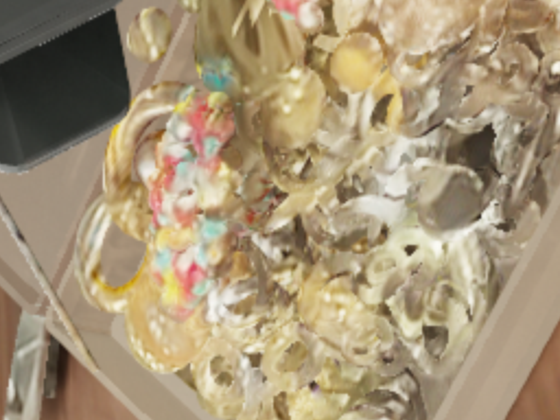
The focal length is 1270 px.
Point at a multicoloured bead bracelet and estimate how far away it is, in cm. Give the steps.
Location: (213, 259)
Edges: (193, 91), (198, 306)
Size in pixels = √((198 − 193)² + (306 − 91)²) = 215 px
Physical size ≈ 3.5 cm
Distance = focal length × physical size / size in pixels = 1270 × 3.5 / 215 = 20.7 cm
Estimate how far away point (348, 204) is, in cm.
20.4
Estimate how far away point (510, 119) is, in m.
0.197
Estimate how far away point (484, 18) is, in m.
0.188
